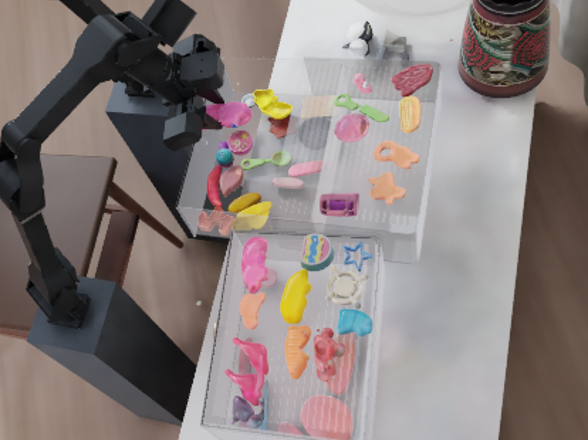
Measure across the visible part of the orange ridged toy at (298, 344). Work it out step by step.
True size ≈ 7.5 cm
Edges: (298, 326), (298, 377)
Size in pixels = 377 - 326 = 51 px
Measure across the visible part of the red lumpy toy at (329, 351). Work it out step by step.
True size ≈ 7.0 cm
Edges: (329, 327), (329, 375)
Size in pixels = 375 - 327 = 48 px
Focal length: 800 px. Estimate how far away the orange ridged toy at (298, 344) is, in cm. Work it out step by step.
Distance = focal length * true size / size in pixels = 800 * 7.5 / 51 = 117.6 cm
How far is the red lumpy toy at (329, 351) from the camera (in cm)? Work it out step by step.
Distance = focal length * true size / size in pixels = 800 * 7.0 / 48 = 116.7 cm
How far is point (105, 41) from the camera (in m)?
1.07
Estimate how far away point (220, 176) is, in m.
1.48
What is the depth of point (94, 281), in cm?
148.4
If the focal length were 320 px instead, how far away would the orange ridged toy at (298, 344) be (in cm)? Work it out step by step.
Distance = focal length * true size / size in pixels = 320 * 7.5 / 51 = 47.1 cm
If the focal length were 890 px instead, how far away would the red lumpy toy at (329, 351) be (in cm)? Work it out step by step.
Distance = focal length * true size / size in pixels = 890 * 7.0 / 48 = 129.8 cm
